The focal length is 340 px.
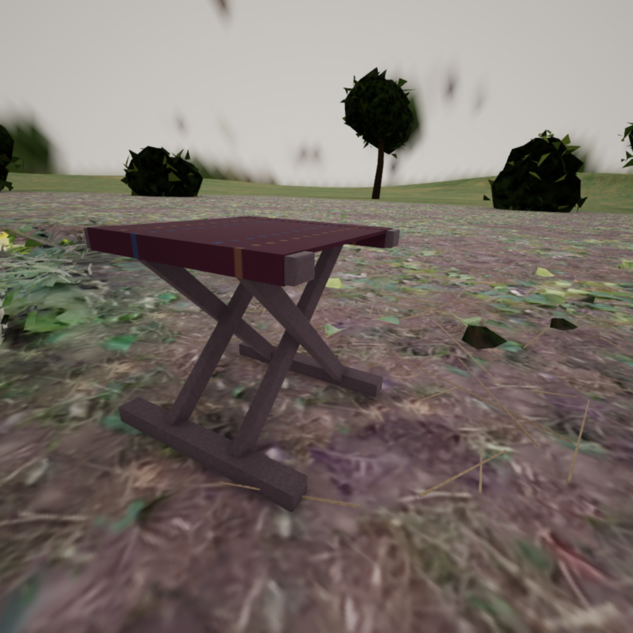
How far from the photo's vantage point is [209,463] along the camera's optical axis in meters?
0.365

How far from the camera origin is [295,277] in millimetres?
243

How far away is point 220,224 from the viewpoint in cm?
42.7

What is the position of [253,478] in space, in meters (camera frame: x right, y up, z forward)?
(-0.061, -0.157, 0.334)

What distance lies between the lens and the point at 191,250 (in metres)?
0.284

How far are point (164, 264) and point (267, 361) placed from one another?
27.4cm

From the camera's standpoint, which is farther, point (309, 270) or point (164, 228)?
point (164, 228)

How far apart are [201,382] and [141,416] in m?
0.078

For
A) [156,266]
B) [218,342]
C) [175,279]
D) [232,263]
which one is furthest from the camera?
[218,342]

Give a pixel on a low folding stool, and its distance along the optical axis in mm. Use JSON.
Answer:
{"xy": [177, 244], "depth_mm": 291}

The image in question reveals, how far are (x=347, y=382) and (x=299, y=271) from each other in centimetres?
31.2

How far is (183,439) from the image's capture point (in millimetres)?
379

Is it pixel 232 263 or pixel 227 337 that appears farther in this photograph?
pixel 227 337

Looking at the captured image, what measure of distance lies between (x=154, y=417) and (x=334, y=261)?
295 mm

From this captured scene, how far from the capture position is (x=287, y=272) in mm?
245

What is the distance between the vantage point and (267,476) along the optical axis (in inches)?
13.12

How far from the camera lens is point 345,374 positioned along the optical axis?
523 millimetres

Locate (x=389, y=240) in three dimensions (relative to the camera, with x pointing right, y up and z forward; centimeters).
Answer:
(9.1, 9.5, 42.8)
